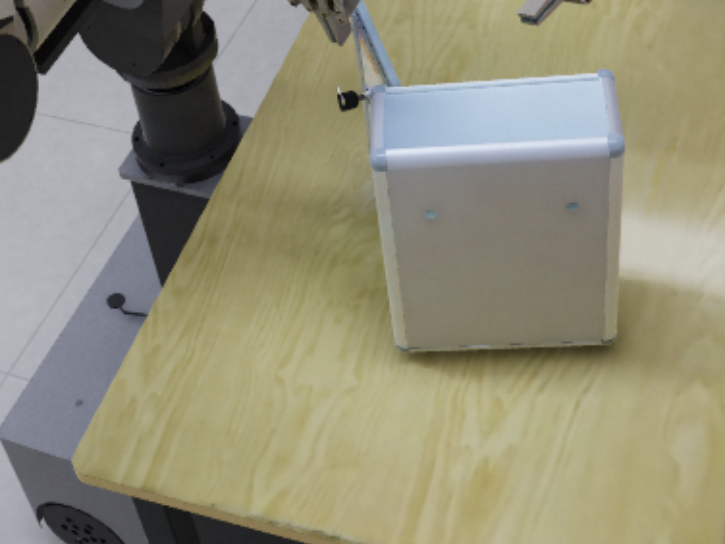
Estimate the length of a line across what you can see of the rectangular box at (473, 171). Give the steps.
Actual size ≈ 21.1 cm
Endpoints: (372, 175), (624, 166)
Size in the image = sqrt((624 - 372)^2 + (175 - 166)^2) = 252 px
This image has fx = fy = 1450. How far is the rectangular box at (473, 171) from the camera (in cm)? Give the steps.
Distance from the camera = focal length * actual size / size in the image = 1450 * 21.1 / 252 = 121.4 cm
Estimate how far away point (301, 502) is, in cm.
134.0
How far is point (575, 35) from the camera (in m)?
1.73
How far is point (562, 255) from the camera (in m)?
1.31
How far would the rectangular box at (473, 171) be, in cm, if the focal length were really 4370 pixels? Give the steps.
Distance from the camera = focal length * actual size / size in the image = 4370 * 21.1 / 252 = 365.9 cm
